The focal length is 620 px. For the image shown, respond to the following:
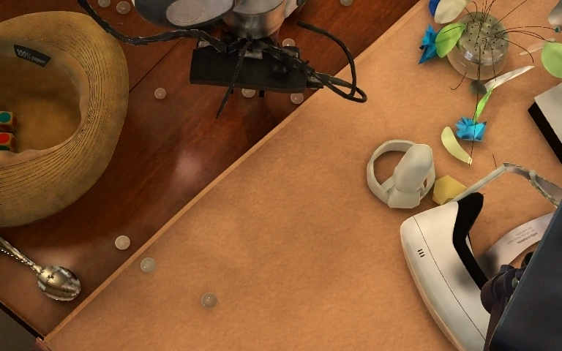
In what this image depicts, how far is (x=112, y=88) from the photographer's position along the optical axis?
0.750 metres

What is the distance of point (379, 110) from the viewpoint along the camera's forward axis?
914 millimetres

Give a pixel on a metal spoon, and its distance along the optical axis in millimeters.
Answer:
(65,289), 781 millimeters

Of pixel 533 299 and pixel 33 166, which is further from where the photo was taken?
pixel 33 166

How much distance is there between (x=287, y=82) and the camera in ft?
2.316

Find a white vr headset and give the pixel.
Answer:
[430,268]

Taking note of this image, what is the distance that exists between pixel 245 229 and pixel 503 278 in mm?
458

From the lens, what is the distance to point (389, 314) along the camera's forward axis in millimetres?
796

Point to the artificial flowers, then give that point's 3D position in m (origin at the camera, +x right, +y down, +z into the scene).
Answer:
[470, 55], at (0.275, -0.174, 0.904)

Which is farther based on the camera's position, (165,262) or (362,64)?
(362,64)

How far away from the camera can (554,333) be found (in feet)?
0.938

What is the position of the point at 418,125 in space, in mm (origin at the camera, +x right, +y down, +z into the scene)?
(201, -73, 908)

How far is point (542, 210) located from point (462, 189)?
131 mm

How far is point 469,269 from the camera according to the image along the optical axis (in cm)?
72.8

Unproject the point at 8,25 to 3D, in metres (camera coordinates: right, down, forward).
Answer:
(-0.353, -0.194, 0.805)

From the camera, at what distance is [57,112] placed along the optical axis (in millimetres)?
883

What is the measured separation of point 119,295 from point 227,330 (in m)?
0.143

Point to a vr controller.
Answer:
(413, 166)

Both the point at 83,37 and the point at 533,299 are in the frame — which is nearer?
the point at 533,299

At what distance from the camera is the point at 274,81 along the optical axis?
70.5 centimetres

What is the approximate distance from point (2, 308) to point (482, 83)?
72.1 centimetres
